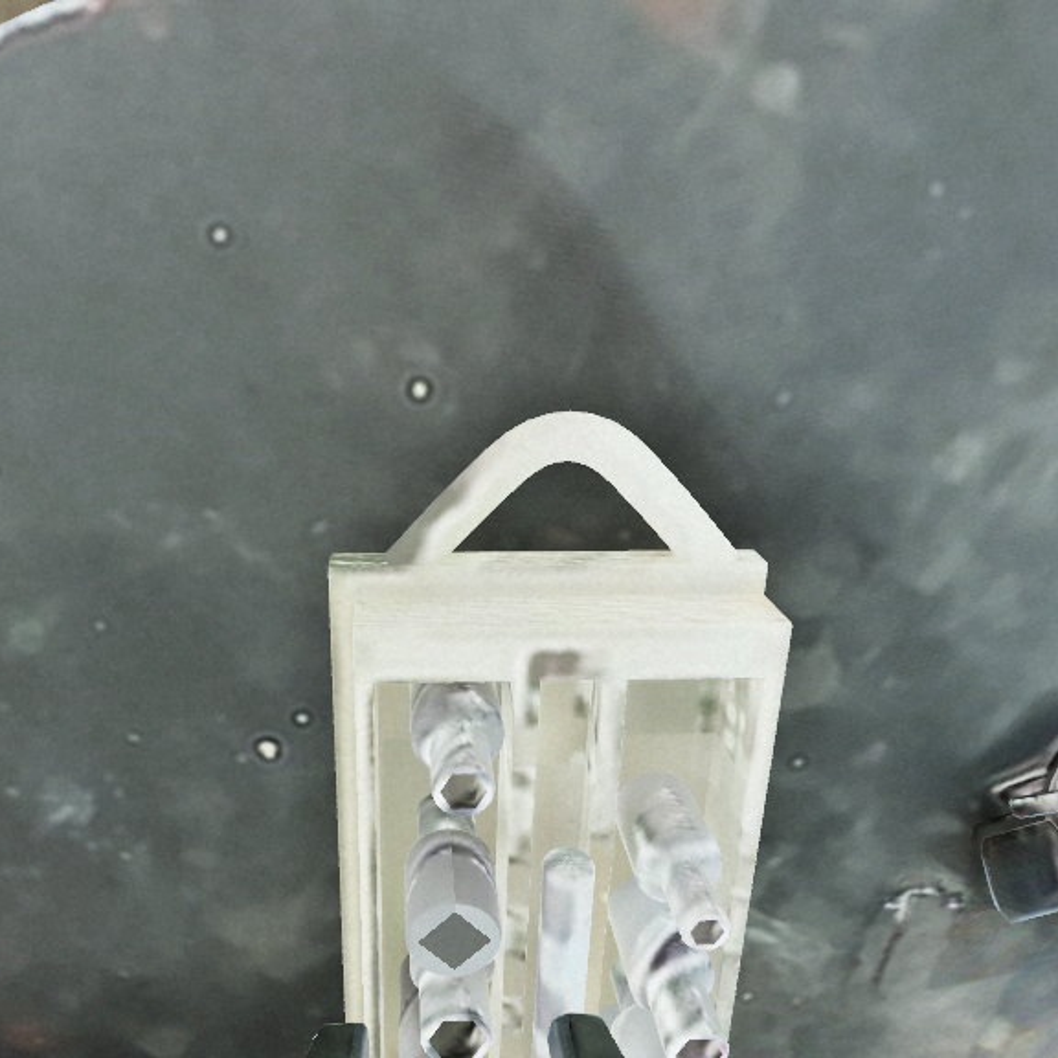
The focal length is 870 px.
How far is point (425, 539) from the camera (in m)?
0.112
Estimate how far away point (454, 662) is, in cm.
10.7
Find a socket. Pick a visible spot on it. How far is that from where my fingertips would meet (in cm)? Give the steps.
Where the fingertips would meet: at (459, 1057), depth ≈ 9.1 cm
Socket: at (445, 878), depth ≈ 10.8 cm
Forward = object depth - fingertip depth = 10.8 - 9.1 = 1.7 cm
Right of the fingertips ≈ -0.1 cm
Down from the fingertips ≈ -1.2 cm
Distance = √(forward² + right² + down²) = √(1.7² + (-0.1)² + (-1.2)²) = 2.1 cm
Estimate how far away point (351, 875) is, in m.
0.128
